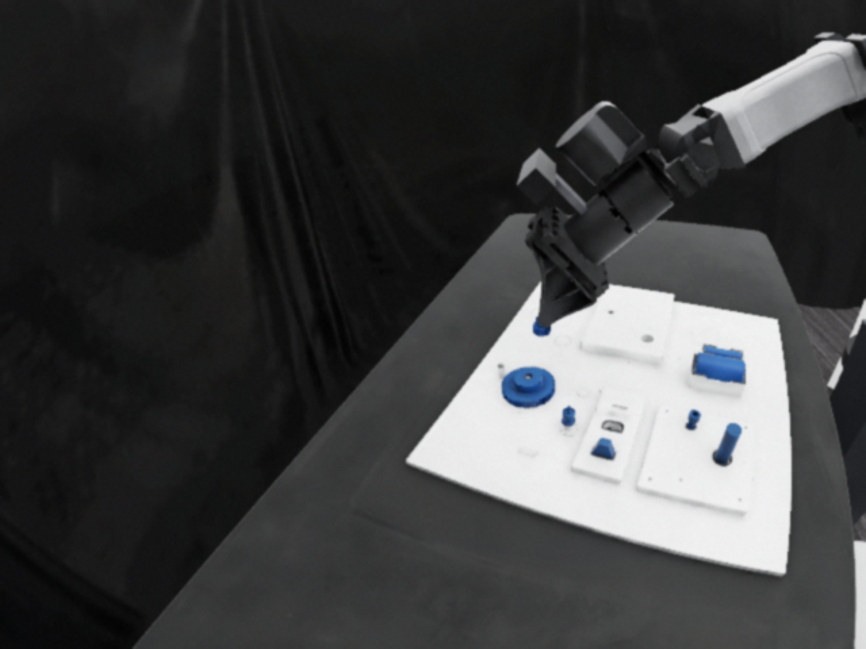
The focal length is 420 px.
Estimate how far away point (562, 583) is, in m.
0.286
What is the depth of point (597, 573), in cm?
28.5
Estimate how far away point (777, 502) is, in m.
0.271
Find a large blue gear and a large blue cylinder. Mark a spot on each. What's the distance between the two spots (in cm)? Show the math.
Large blue gear: pixel (540, 386), depth ~ 45.8 cm
Large blue cylinder: pixel (712, 364), depth ~ 39.5 cm
Difference in the image plane ~ 19.0 cm
Depth difference = 45.8 - 39.5 = 6.3 cm
Distance = sqrt(difference in the image plane**2 + depth difference**2) = sqrt(19.0**2 + 6.3**2) = 20.0 cm
